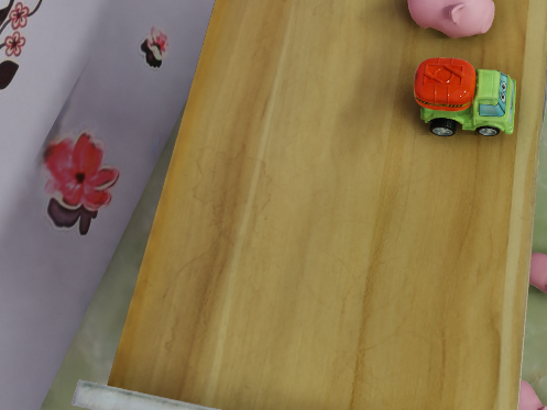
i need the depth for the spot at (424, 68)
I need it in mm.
Estimated at 361 millimetres.
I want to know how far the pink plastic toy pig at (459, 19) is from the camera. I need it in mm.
383 millimetres or so.
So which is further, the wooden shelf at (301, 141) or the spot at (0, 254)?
Looks like the spot at (0, 254).
